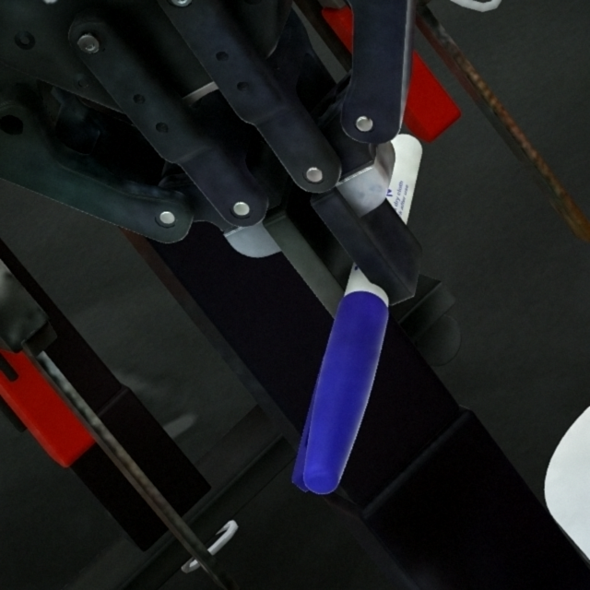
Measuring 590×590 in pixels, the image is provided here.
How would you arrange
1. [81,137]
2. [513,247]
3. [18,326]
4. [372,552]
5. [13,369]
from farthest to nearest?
[513,247] → [372,552] → [13,369] → [18,326] → [81,137]

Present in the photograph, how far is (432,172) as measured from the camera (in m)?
2.411

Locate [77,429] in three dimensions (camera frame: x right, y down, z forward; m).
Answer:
(-0.091, 0.056, 0.937)

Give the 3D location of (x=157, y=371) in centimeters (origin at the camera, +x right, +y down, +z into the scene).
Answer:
(-14.9, 8.2, 242.0)

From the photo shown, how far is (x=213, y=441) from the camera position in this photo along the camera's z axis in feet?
7.309

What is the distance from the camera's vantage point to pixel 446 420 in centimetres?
105.3

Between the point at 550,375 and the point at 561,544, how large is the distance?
0.884m

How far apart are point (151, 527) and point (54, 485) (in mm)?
470

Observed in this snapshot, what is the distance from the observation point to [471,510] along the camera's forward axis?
1.066 meters

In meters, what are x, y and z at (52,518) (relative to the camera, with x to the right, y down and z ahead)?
(-0.249, 0.230, 2.295)

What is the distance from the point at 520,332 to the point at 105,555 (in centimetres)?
43.5

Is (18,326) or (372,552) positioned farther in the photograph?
(372,552)

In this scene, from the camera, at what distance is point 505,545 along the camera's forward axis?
3.538 feet

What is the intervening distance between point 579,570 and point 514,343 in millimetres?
951

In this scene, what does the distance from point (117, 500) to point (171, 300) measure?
680mm

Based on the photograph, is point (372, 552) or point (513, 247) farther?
point (513, 247)

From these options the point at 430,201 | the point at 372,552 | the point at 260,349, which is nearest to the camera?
the point at 260,349

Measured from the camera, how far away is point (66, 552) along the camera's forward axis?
2222 mm

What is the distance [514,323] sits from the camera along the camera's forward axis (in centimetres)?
207.4

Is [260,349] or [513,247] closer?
[260,349]

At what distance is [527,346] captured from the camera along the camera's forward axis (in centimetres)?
203.0

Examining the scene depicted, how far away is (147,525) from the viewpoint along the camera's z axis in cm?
189.5

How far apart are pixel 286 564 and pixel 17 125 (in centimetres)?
146.5
